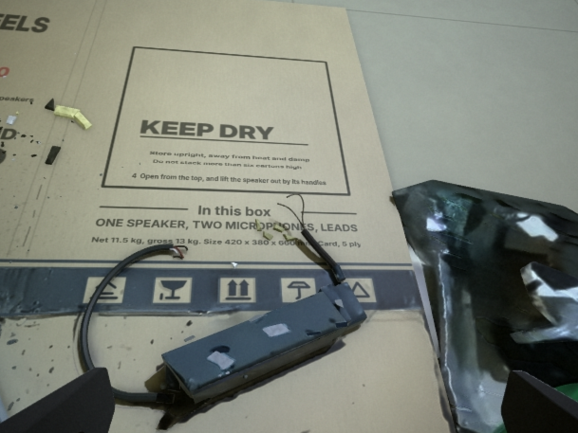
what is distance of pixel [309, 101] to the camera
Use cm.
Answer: 77.2
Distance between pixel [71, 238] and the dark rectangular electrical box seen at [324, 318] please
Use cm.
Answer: 34.5
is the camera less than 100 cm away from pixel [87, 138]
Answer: Yes.
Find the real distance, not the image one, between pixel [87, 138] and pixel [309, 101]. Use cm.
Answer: 38.0
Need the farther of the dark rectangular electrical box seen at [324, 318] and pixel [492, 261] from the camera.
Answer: pixel [492, 261]
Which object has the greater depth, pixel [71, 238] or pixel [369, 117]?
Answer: pixel [369, 117]
